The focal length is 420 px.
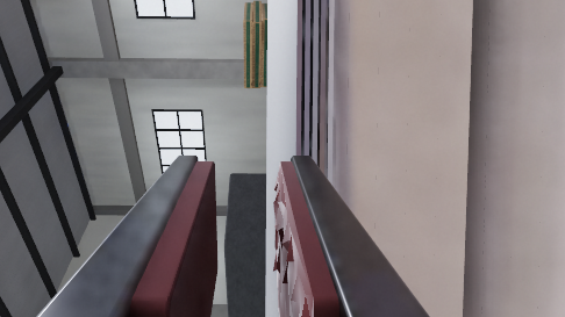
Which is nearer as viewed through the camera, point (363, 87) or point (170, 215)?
point (170, 215)

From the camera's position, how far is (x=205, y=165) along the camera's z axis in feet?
0.224

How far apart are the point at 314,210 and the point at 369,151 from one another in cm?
6.7

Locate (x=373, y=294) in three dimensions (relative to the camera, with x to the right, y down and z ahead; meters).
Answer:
(0.007, 0.010, 0.032)

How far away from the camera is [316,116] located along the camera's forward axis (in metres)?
0.111

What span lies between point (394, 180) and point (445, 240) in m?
0.020

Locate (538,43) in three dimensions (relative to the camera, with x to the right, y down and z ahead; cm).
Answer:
(7.0, -3.1, 12.2)

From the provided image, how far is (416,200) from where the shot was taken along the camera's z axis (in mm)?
111

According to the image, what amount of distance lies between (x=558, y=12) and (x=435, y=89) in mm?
43

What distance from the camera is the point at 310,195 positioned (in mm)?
53

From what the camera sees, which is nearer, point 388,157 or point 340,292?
point 340,292

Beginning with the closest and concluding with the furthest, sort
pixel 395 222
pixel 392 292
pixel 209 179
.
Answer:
pixel 392 292 < pixel 209 179 < pixel 395 222

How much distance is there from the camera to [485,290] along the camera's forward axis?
4.70 inches

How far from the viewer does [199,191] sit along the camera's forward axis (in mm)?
56

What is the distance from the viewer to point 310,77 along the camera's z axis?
0.115 meters

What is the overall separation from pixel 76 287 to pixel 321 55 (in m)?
0.094

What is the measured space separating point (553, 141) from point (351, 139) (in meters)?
0.056

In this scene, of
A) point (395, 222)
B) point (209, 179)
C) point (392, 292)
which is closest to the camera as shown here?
point (392, 292)

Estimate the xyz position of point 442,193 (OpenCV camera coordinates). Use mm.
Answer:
(41, 9, 111)

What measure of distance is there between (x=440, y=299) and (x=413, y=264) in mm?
11

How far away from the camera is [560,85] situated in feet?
0.397

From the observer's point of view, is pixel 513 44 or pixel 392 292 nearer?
pixel 392 292

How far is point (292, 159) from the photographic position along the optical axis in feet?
0.235
